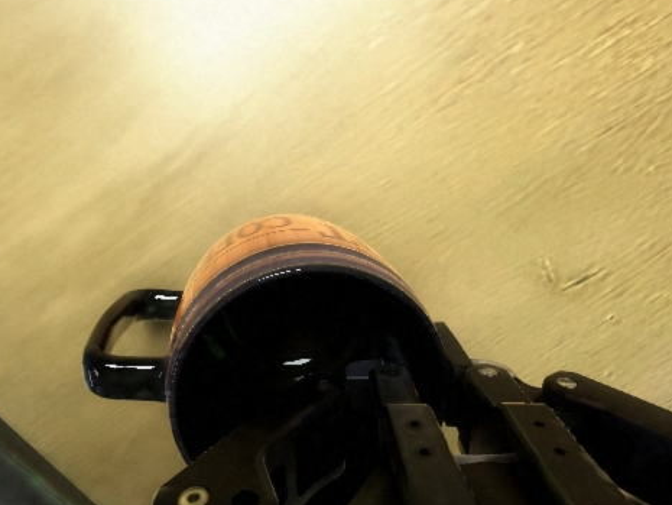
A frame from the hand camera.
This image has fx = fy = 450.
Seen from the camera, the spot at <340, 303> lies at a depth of 23.3 cm.
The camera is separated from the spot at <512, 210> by 24.6 cm.
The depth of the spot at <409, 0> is 21.4 cm.
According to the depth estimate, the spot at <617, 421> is 10.7 cm from the camera.
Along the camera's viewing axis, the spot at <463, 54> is 22.4 cm out.
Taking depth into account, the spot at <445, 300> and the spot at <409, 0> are 14.1 cm apart.
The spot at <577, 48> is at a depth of 23.4 cm.
